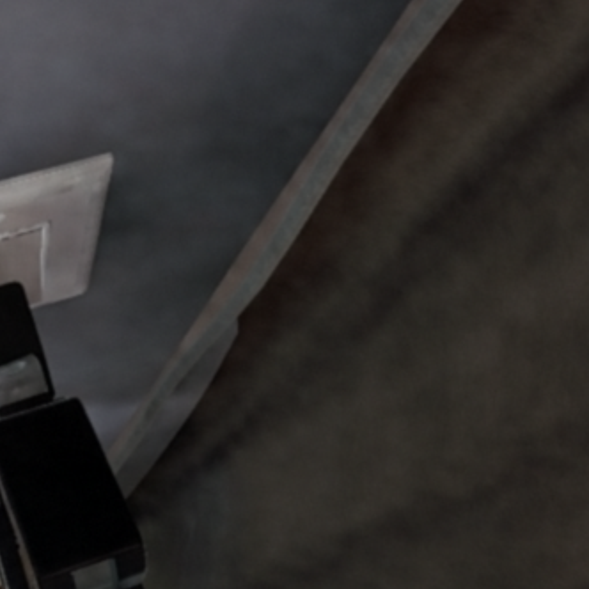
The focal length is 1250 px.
Range to the spot at (243, 582)? Round it. Answer in a sentence. -> That's 82 centimeters.
Is the spot at (362, 460) nearer than 50 centimeters to the camera or not? Answer yes or no. -> no
Need the farther of the spot at (494, 272) and the spot at (180, 565) from the camera. Answer in a sentence. -> I'd go with the spot at (180, 565).
Tell me how far into the scene the spot at (107, 510) sits, measured from the camera. Round it. Answer in a sentence. -> It's 32 centimeters away.
